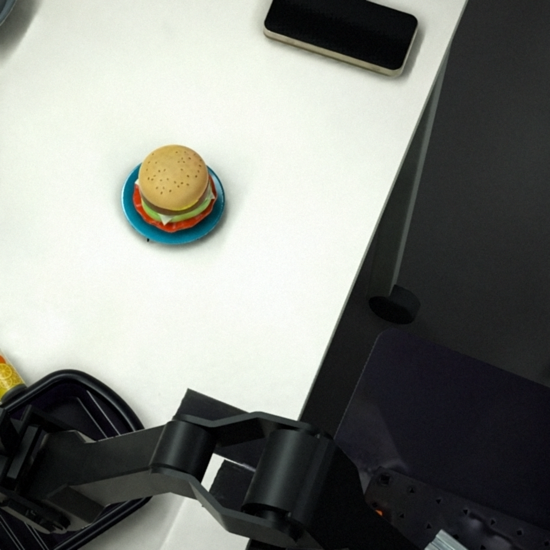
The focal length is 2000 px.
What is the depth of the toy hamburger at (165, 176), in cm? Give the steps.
Physical size ≈ 6.6 cm
Edge pixels: (138, 176), (208, 176)
Apparent size = 208 − 138 = 70 px
Depth = focal length × physical size / apparent size = 2000 × 6.6 / 70 = 188.6 cm
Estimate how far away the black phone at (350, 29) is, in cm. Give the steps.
Physical size ≈ 14.9 cm
Edge pixels: (270, 4), (410, 49)
Apparent size = √((410 − 270)² + (49 − 4)²) = 147 px
Depth = focal length × physical size / apparent size = 2000 × 14.9 / 147 = 202.7 cm
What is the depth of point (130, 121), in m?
1.98
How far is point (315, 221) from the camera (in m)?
1.94
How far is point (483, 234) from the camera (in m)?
2.77
